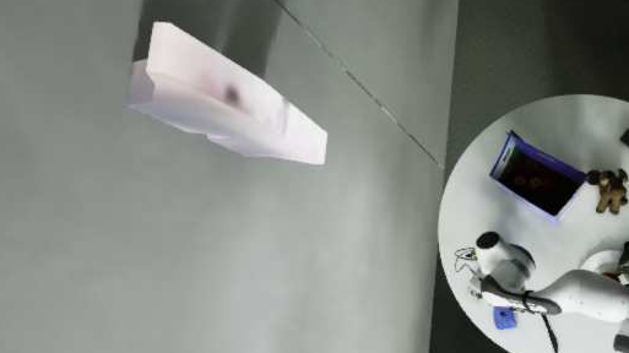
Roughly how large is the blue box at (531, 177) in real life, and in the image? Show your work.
Actual span ~ 26.0 cm
Opposite edges: (498, 158), (573, 201)
Apparent span = sqrt((573 - 498)**2 + (201 - 158)**2) = 86 px
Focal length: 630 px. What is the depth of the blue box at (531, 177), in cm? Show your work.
Distance = focal length * actual span / apparent span = 630 * 26.0 / 86 = 190.5 cm
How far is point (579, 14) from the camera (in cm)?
326.6
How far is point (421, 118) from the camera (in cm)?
277.4
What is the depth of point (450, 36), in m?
3.281
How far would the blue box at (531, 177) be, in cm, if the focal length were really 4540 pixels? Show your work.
Distance = focal length * actual span / apparent span = 4540 * 26.0 / 86 = 1372.6 cm
